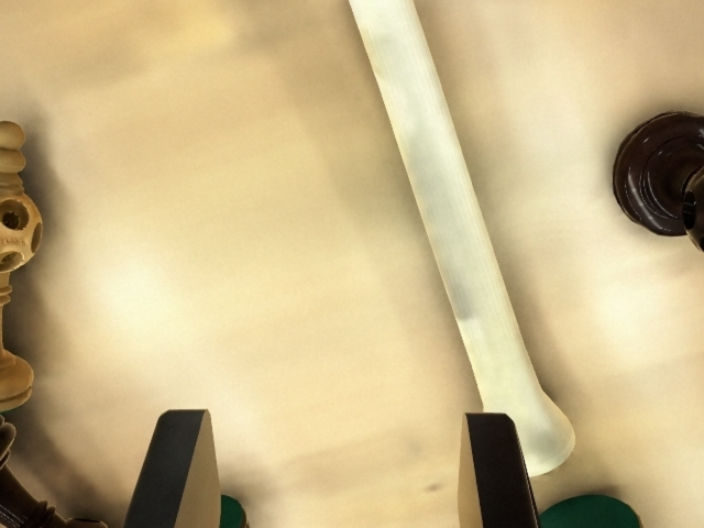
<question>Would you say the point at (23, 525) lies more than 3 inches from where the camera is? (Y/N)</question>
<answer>Y</answer>
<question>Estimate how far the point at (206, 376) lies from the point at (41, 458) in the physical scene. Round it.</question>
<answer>Approximately 2 inches</answer>
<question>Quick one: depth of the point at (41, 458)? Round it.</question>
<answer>Approximately 9 inches</answer>
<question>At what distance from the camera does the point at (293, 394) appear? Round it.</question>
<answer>Approximately 9 inches</answer>
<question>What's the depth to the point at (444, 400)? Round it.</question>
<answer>Approximately 8 inches</answer>
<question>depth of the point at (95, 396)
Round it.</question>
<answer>Approximately 9 inches</answer>
